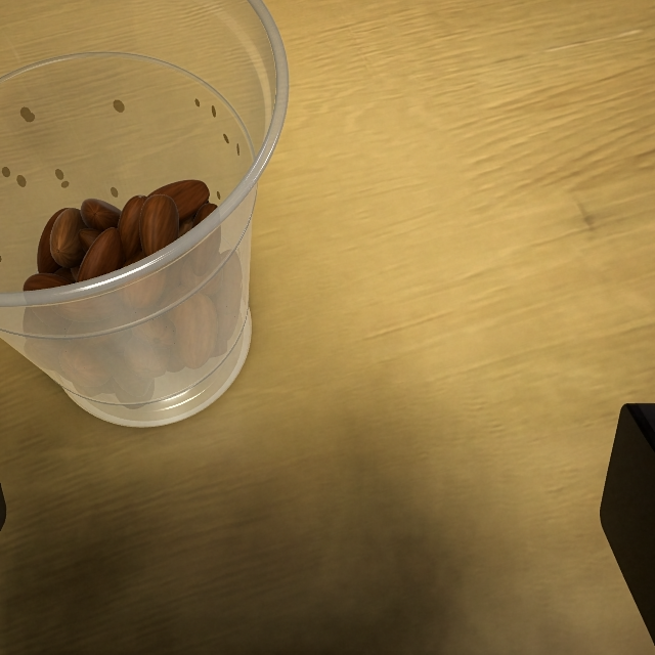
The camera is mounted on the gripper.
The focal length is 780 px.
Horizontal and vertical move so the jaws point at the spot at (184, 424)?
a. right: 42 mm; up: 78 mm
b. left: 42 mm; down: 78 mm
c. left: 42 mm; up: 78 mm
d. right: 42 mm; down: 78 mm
b
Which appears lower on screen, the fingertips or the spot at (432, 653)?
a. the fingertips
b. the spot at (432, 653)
b
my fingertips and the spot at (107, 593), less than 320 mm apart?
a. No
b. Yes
b
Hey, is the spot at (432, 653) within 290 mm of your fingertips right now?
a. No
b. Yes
b
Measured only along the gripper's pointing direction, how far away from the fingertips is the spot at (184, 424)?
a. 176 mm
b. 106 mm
b
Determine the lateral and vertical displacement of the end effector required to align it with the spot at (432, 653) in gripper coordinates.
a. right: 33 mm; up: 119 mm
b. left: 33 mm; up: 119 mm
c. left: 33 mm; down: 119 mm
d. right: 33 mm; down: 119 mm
d
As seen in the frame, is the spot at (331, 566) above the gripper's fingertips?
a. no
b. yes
a
